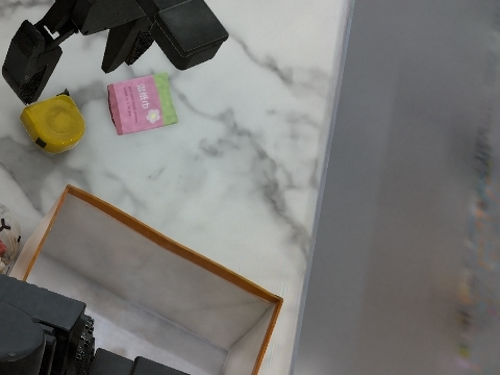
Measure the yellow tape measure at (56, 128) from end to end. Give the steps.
True size ~ 5.0 cm
Edges: (42, 101), (67, 149)
Size in the image = sqrt((67 - 42)**2 + (149 - 101)**2) = 54 px
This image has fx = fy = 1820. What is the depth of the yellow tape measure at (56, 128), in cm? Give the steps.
Depth = focal length * true size / size in the image = 1820 * 5.0 / 54 = 168.5 cm
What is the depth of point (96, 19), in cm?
151.4
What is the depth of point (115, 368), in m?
1.269
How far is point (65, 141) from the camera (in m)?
1.661
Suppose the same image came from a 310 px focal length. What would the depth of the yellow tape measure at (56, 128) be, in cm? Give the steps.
Depth = focal length * true size / size in the image = 310 * 5.0 / 54 = 28.7 cm
